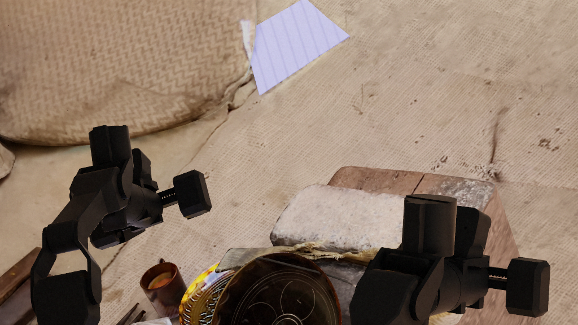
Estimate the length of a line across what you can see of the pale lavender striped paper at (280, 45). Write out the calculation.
Real span ≈ 15.6 cm
Opposite edges: (251, 65), (325, 16)
Span in pixels = √((325 − 251)² + (65 − 16)²) = 89 px
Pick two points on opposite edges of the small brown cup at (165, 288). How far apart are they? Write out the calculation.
Real span ≈ 6.1 cm
Opposite edges: (148, 299), (182, 278)
Span in pixels = √((182 − 148)² + (299 − 278)²) = 40 px
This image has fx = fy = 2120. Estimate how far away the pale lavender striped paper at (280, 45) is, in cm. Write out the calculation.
Depth = focal length × real span ÷ span in pixels = 2120 × 15.6 ÷ 89 = 371.6 cm
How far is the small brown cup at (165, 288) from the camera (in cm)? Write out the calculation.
Depth = focal length × real span ÷ span in pixels = 2120 × 6.1 ÷ 40 = 323.3 cm
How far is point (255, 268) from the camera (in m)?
2.681
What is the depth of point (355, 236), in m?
2.711
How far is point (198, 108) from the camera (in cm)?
361.6
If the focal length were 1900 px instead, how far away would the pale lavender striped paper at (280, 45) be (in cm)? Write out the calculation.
Depth = focal length × real span ÷ span in pixels = 1900 × 15.6 ÷ 89 = 333.0 cm
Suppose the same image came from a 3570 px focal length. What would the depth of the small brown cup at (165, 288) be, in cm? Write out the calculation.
Depth = focal length × real span ÷ span in pixels = 3570 × 6.1 ÷ 40 = 544.4 cm
